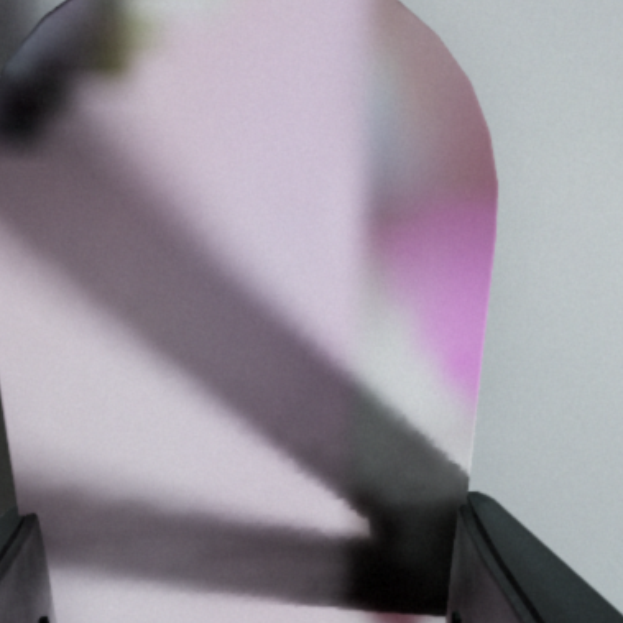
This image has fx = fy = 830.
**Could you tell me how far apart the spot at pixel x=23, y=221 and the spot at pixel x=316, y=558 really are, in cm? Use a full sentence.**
From the spot at pixel x=23, y=221 to the spot at pixel x=316, y=558 it is 5 cm.

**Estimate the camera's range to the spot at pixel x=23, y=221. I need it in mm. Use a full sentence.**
Measured from the camera, the spot at pixel x=23, y=221 is 74 mm away.

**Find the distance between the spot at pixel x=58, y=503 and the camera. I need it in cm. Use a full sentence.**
The z-distance from the camera to the spot at pixel x=58, y=503 is 9 cm.

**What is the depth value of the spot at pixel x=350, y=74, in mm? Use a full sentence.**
The z-distance from the camera to the spot at pixel x=350, y=74 is 69 mm.

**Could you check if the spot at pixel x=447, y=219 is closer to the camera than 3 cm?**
Nope.

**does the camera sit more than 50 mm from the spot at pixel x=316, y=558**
Yep.

